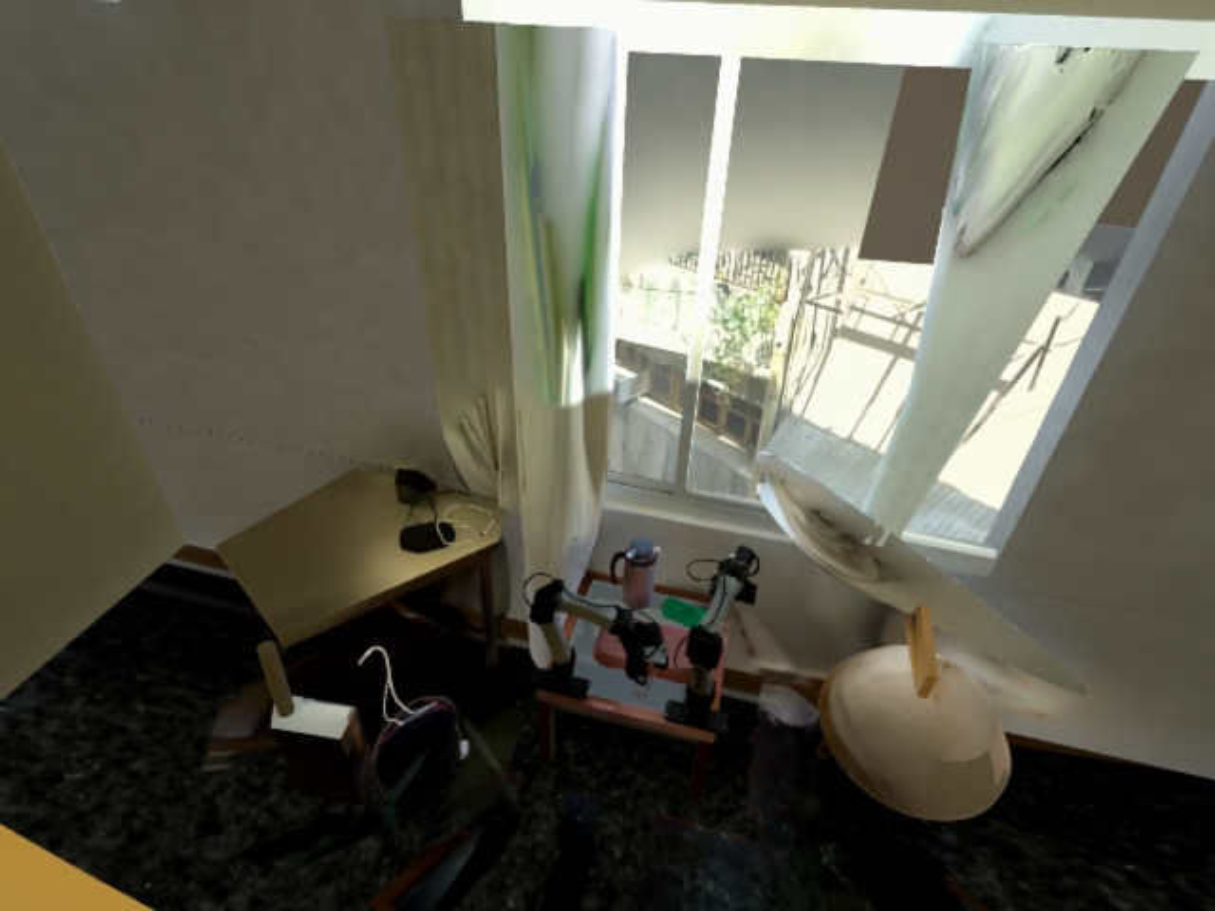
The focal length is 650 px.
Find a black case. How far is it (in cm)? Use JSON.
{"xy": [424, 539], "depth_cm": 226.5}
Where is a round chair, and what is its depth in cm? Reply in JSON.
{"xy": [885, 714], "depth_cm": 205.0}
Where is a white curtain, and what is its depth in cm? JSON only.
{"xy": [1084, 101], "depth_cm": 136.1}
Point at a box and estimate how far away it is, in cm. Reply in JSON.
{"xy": [317, 762], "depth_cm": 210.5}
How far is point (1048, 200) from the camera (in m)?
1.470
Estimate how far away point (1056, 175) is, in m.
1.442
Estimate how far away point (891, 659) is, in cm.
219.4
